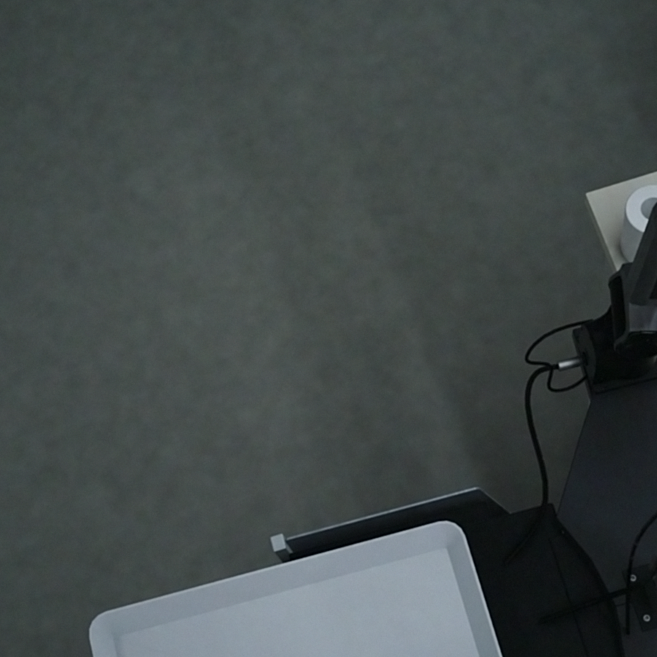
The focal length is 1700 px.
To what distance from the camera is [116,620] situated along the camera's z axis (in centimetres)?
203.0

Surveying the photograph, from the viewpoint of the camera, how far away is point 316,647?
2.027 metres

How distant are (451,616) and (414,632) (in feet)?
0.156

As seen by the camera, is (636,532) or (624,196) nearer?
(636,532)

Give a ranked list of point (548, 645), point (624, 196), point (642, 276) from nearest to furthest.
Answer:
point (642, 276) → point (548, 645) → point (624, 196)

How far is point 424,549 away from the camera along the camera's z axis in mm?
2062

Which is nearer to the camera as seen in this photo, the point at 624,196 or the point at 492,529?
the point at 492,529

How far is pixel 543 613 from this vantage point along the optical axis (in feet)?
6.661

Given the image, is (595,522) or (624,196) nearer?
(595,522)

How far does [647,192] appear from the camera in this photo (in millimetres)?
2164

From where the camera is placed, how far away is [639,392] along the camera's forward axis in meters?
2.116

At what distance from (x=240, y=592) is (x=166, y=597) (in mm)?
89

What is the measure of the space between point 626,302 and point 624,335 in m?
0.038

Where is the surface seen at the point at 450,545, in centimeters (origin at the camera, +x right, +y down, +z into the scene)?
(14.7, 26.2, 205.8)

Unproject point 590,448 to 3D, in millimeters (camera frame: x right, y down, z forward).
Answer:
(321, 147, 2089)

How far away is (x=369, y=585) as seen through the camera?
205.4 centimetres

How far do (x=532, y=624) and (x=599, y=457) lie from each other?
0.222 m

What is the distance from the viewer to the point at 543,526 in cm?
207.4

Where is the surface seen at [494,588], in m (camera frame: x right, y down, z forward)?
(0.199, 0.312, 2.047)

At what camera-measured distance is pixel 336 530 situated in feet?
6.894

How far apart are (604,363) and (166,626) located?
614 mm

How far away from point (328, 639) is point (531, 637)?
24.1 centimetres

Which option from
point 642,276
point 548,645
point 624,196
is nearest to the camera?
point 642,276
